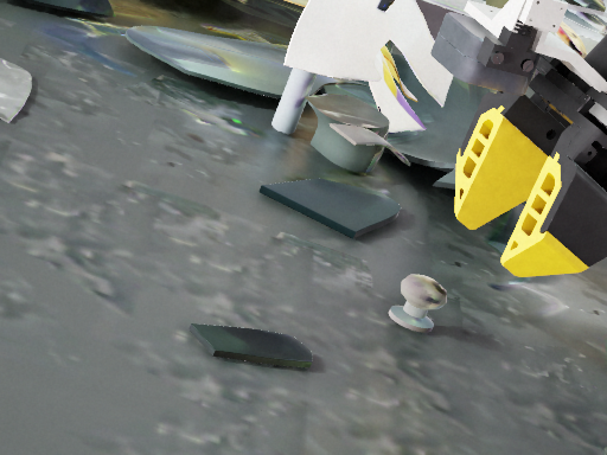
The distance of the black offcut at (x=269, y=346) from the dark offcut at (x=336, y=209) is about 20 cm.
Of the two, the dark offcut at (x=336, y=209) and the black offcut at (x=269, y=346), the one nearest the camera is the black offcut.
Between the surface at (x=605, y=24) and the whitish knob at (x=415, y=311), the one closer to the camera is the whitish knob at (x=415, y=311).
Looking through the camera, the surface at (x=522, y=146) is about 100 cm away.
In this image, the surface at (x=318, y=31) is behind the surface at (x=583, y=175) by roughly 24 cm.
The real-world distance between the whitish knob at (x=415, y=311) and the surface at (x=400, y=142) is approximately 26 cm.
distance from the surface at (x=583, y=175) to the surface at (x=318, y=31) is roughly 29 cm
